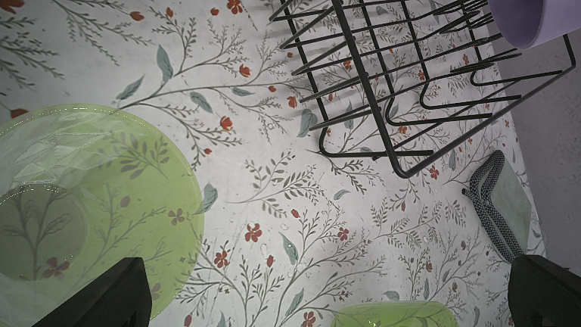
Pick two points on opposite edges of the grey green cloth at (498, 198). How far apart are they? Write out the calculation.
Real size ≈ 13.7 cm
Edge pixels: (478, 167), (527, 244)
Size in the image = √((527 − 478)² + (244 − 167)²) = 91 px
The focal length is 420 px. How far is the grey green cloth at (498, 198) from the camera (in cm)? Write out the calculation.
Depth = focal length × real size / size in the image = 420 × 13.7 / 91 = 63.2 cm
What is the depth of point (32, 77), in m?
0.267
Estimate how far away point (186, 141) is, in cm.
32.5
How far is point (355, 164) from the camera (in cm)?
43.9
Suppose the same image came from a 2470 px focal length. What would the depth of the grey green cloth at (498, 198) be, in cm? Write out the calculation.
Depth = focal length × real size / size in the image = 2470 × 13.7 / 91 = 371.9 cm
